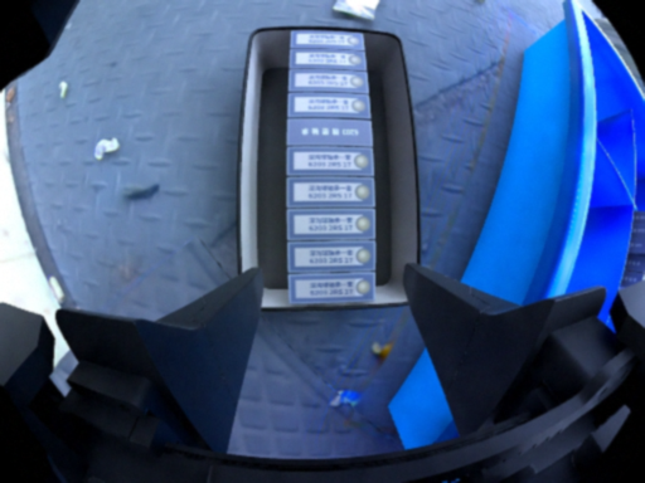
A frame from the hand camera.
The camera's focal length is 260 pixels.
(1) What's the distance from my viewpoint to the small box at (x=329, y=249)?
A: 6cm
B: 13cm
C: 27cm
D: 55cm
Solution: B: 13cm
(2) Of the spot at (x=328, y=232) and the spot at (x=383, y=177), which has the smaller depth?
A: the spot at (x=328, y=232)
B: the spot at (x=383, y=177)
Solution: A: the spot at (x=328, y=232)
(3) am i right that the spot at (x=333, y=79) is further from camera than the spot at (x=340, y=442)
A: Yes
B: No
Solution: B: No
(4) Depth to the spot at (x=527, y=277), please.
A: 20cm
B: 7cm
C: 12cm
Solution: C: 12cm
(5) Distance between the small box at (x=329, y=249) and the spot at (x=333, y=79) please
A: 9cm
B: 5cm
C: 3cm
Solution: A: 9cm
